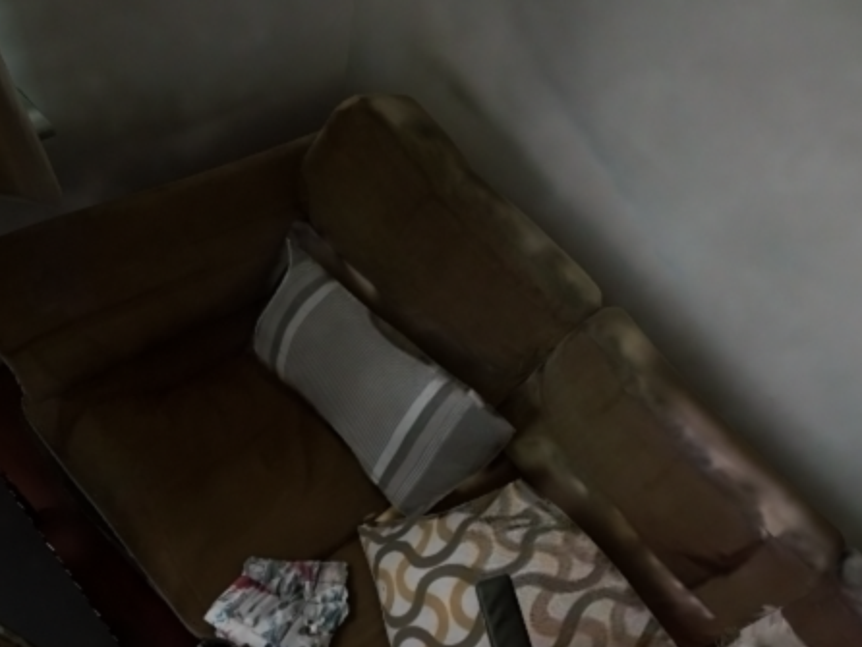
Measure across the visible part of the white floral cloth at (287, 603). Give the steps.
True size ≈ 20.4 cm
Opposite edges: (241, 575), (334, 632)
Size in the image = √((334 - 241)² + (632 - 575)²) = 109 px
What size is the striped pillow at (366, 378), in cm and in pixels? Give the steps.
True size ≈ 58.2 cm
Opposite edges: (277, 289), (467, 479)
Size in the image = √((467 - 277)² + (479 - 289)²) = 269 px
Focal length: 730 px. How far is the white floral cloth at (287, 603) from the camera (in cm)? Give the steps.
Depth = focal length × true size / size in the image = 730 × 20.4 / 109 = 136.6 cm
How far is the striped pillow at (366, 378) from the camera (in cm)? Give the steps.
Depth = focal length × true size / size in the image = 730 × 58.2 / 269 = 157.9 cm
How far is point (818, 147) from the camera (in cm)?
128.9
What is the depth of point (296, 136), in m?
2.131
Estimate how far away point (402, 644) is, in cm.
134.7
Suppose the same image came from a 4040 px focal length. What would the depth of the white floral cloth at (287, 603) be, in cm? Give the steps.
Depth = focal length × true size / size in the image = 4040 × 20.4 / 109 = 756.1 cm
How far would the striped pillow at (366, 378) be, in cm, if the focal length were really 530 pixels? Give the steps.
Depth = focal length × true size / size in the image = 530 × 58.2 / 269 = 114.7 cm
